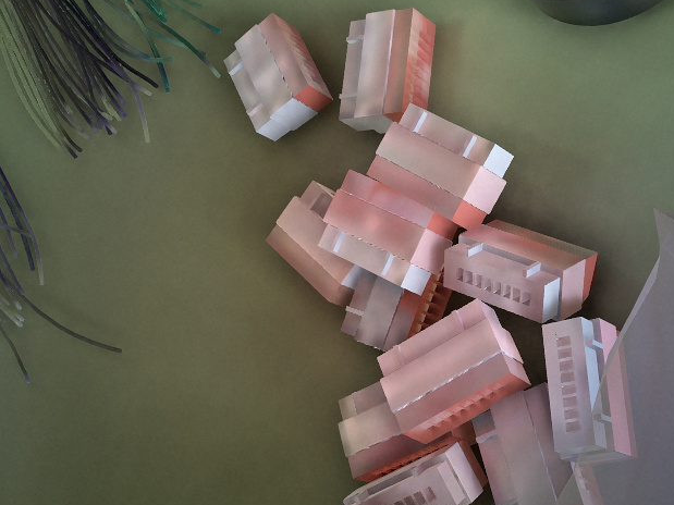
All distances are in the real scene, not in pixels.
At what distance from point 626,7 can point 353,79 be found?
79mm

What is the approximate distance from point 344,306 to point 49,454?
4.67 inches

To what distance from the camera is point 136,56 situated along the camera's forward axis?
1.428ft

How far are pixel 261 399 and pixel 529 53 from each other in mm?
121

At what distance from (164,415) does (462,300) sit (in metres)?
0.10

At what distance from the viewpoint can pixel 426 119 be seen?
336 mm

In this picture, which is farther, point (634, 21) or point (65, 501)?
point (65, 501)

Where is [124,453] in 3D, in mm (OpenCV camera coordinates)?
(-63, 60, 399)

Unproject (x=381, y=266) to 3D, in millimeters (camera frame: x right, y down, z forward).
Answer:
(11, 3, 330)

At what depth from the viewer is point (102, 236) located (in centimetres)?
42.8

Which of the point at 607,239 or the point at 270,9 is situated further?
the point at 270,9

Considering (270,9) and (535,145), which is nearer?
(535,145)

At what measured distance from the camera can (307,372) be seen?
36.8 centimetres

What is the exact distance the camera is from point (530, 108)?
13.71 inches

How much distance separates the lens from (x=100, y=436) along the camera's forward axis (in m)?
0.41

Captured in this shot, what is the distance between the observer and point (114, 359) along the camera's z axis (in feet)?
1.35

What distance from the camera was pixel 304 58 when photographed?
1.281 feet

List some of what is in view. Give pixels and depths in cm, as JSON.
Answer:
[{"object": "loose housing", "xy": [375, 83], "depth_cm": 36.3}]
